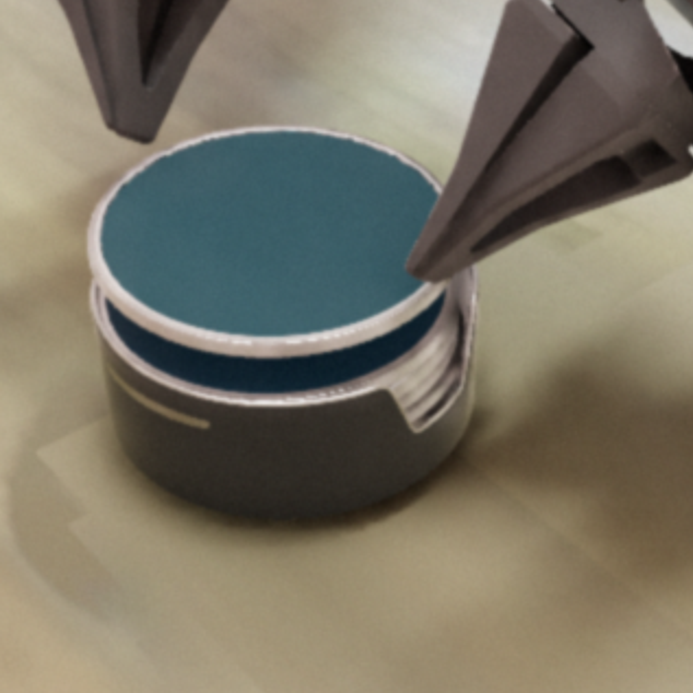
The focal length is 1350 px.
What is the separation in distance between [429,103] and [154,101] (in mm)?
185

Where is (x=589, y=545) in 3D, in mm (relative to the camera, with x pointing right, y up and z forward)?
(69, -56, 378)

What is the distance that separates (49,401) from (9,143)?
0.16 metres

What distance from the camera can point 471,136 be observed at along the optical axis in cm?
33.0

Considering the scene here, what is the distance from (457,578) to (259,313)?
91 millimetres

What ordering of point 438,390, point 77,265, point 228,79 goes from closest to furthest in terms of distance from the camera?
point 438,390
point 77,265
point 228,79

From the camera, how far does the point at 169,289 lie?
370mm

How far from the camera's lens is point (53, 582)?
373mm

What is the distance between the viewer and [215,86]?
1.912 ft

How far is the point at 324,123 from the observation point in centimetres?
55.8

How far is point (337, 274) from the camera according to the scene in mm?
375

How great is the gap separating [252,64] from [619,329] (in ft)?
0.75

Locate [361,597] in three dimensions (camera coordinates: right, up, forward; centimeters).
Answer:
(0.4, -6.8, 36.6)

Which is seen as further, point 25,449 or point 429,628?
point 25,449

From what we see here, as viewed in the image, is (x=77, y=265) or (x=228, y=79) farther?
(x=228, y=79)

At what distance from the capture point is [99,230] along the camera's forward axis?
1.277 ft

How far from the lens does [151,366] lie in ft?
1.23

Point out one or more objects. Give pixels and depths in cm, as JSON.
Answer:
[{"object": "dark teal coaster", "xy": [180, 267], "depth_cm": 37.7}, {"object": "black coaster holder", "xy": [379, 438], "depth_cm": 37.4}]
